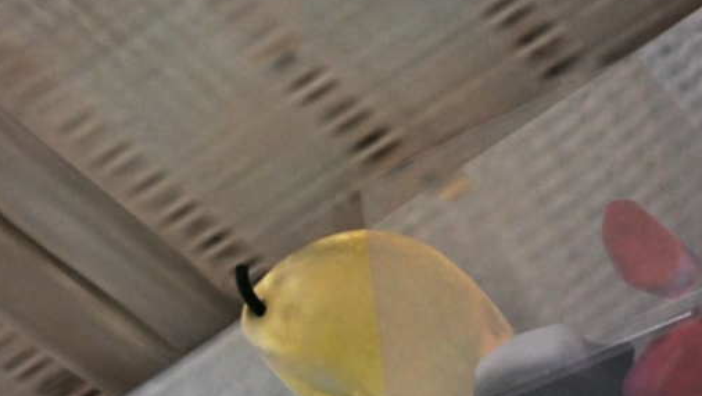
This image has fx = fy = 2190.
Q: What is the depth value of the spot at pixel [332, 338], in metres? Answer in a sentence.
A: The camera sees the spot at pixel [332, 338] at a depth of 0.604 m.
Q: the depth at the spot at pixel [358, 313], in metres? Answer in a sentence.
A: The distance from the camera to the spot at pixel [358, 313] comes out to 0.607 m.
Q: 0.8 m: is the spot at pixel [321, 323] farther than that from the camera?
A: No
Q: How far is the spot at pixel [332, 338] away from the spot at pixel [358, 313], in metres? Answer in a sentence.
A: The spot at pixel [332, 338] and the spot at pixel [358, 313] are 0.010 m apart.
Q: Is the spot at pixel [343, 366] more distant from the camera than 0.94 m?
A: No
